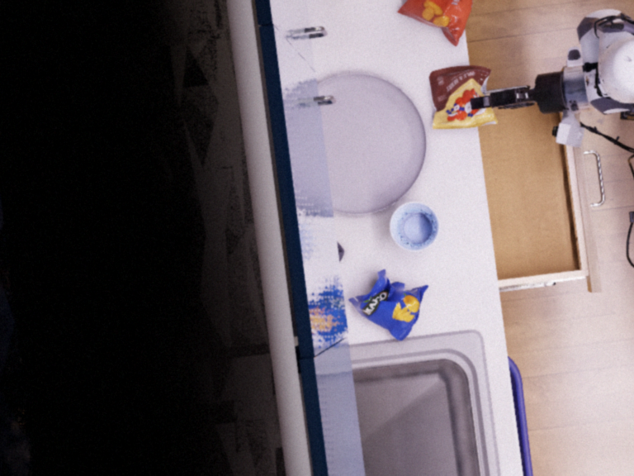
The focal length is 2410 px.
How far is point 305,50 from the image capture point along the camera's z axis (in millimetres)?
3770

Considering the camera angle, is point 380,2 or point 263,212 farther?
point 380,2

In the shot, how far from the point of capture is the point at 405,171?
14.794ft

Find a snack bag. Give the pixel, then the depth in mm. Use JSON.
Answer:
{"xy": [469, 83], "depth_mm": 4463}

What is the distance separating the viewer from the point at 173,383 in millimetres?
3129

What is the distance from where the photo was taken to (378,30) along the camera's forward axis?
4.52 metres

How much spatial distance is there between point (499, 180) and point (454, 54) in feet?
0.95

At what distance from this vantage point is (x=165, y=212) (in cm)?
313.1

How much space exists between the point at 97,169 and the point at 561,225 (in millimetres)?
2005

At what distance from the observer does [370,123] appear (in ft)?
14.80

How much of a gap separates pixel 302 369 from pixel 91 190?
0.36m

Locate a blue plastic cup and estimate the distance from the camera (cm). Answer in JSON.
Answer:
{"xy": [422, 224], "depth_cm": 450.9}

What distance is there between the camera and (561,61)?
534.8 cm

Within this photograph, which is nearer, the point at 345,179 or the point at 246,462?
the point at 246,462

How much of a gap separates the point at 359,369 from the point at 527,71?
110.4cm

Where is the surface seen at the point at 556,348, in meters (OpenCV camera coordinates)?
(0.531, 0.244, 5.345)

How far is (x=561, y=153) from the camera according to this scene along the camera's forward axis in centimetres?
464.7

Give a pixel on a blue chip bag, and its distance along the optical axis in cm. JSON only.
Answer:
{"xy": [387, 304], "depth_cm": 444.4}

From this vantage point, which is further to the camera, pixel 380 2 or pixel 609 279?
pixel 609 279

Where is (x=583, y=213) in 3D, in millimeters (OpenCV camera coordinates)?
(501, -46, 4537)
